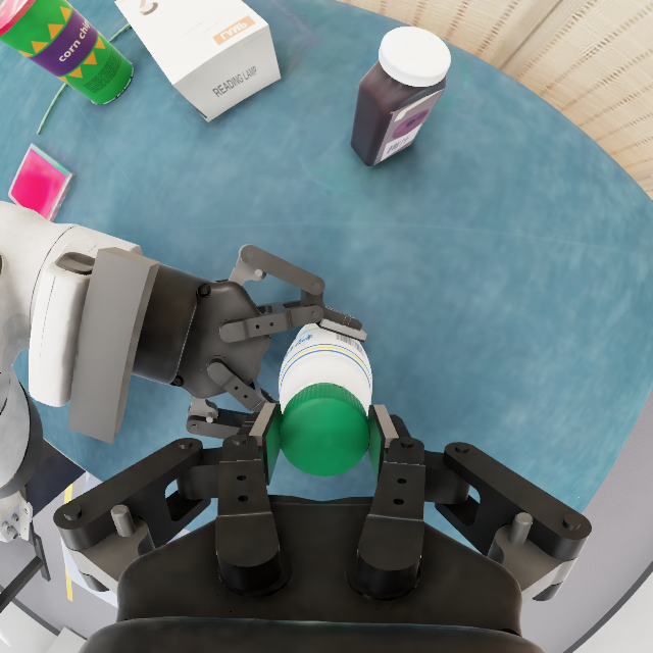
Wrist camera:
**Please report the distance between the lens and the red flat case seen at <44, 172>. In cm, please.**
30.2 centimeters

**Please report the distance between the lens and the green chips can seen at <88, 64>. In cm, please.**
21.7 centimeters

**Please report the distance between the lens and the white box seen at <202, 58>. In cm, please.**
21.3 centimeters

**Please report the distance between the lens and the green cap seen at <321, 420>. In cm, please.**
13.9 centimeters

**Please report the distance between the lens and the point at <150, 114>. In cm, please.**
30.3 centimeters

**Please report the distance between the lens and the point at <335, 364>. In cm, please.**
18.0 centimeters

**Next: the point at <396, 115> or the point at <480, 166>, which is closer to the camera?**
the point at <396, 115>

